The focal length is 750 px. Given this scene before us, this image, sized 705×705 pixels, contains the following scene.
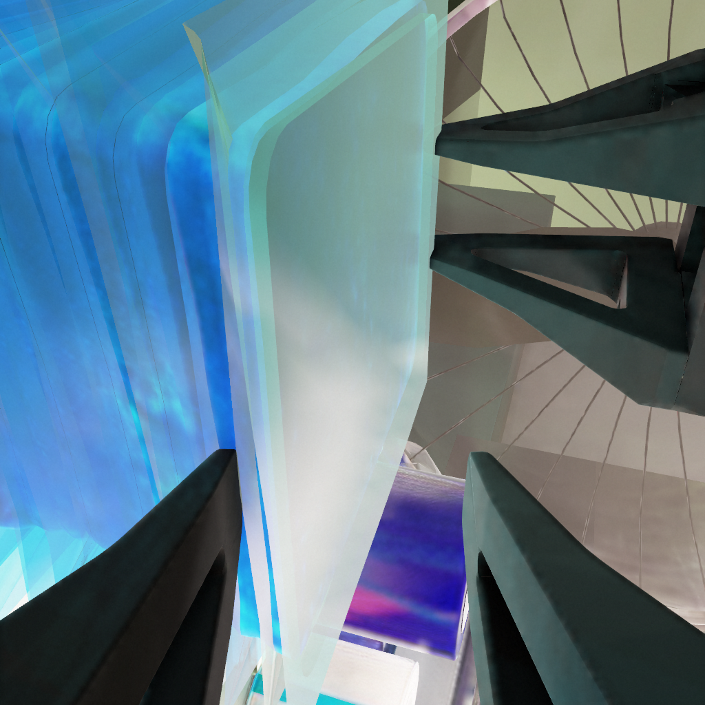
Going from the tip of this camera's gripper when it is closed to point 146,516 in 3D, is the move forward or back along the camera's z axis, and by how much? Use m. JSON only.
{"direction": "back", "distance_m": 0.029}

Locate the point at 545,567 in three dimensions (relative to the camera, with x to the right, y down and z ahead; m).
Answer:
(0.019, 0.022, 0.075)

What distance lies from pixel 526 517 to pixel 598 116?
15.0 cm

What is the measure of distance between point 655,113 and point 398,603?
38.6 centimetres

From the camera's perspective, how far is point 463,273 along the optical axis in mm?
212

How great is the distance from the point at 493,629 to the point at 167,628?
0.044 metres

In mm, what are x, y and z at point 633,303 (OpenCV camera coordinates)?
(75, -13, 200)

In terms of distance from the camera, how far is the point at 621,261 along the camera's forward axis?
0.745 feet

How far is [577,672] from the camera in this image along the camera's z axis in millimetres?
62

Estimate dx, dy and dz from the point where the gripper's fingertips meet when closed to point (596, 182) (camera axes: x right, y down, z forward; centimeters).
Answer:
(5.7, -6.0, 5.9)

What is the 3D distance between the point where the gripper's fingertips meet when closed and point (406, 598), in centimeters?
39.4

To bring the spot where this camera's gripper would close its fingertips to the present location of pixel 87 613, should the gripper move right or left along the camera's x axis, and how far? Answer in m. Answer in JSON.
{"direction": "left", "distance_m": 0.024}

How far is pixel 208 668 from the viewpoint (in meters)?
0.096

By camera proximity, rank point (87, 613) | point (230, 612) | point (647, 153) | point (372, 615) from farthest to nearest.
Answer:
point (372, 615) > point (647, 153) > point (230, 612) > point (87, 613)

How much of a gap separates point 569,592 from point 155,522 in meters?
0.045

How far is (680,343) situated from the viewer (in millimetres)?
184

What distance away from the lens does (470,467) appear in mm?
110

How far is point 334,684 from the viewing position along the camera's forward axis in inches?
25.18

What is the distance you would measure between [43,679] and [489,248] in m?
0.187

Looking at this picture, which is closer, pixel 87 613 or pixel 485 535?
pixel 87 613

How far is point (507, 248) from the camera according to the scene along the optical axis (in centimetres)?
22.4

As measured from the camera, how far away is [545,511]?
0.291 ft

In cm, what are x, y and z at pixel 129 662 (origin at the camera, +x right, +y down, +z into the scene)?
(-2.0, 2.7, 6.5)

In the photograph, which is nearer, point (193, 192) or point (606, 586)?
point (606, 586)

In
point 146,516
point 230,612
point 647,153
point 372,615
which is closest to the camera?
point 146,516

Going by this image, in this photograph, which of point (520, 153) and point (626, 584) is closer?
point (626, 584)

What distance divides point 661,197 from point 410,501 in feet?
1.195
